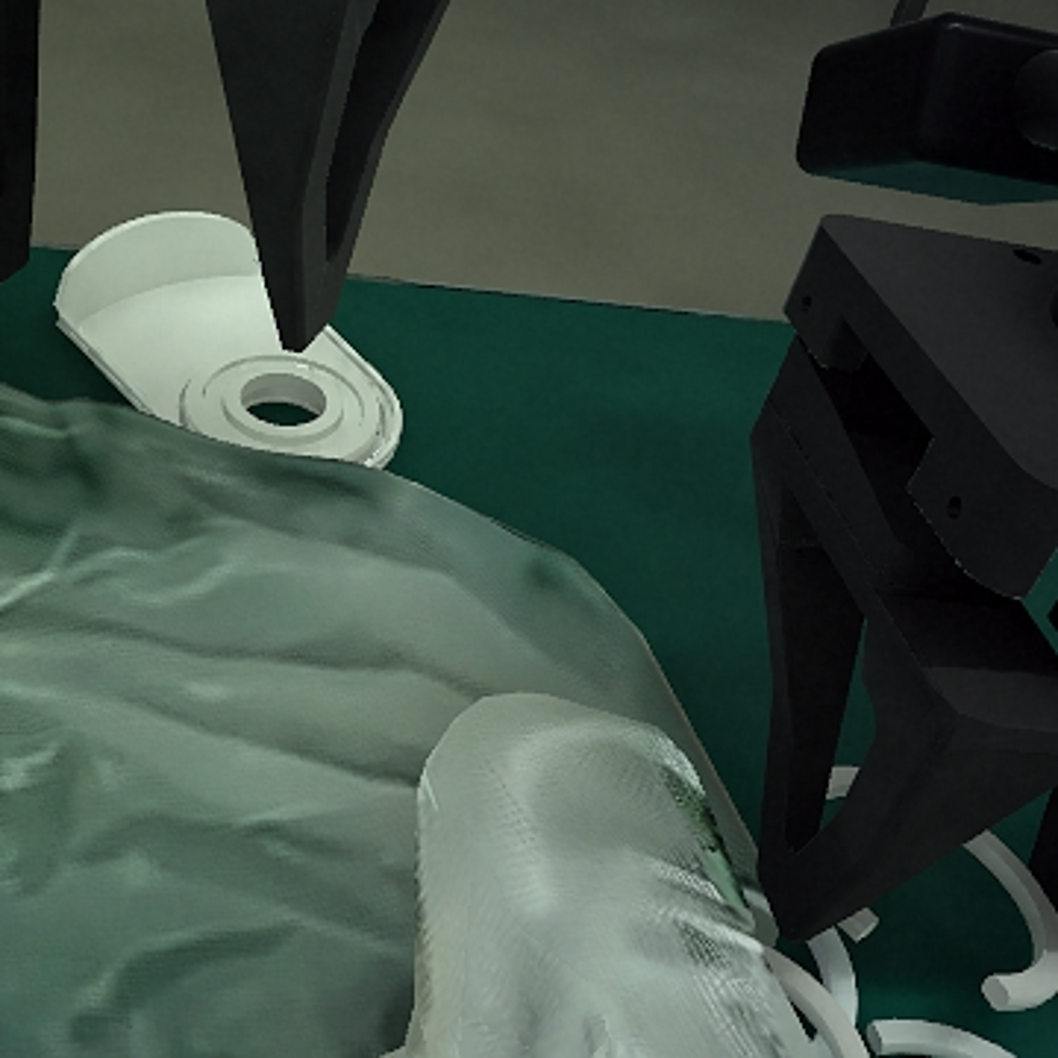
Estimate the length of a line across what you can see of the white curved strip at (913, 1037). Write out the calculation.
True size: about 1.8 cm
Opposite edges: (867, 1035), (986, 1042)
Size in the image = sqrt((986 - 867)^2 + (1042 - 1035)^2) = 119 px
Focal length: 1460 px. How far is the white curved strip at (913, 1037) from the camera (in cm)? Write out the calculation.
Distance from the camera = focal length * true size / size in the image = 1460 * 1.8 / 119 = 22.1 cm
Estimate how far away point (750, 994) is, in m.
0.204
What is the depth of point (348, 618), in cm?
26.9
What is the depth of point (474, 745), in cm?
21.9
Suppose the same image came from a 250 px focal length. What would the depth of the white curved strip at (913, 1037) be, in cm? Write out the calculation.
Distance from the camera = focal length * true size / size in the image = 250 * 1.8 / 119 = 3.8 cm
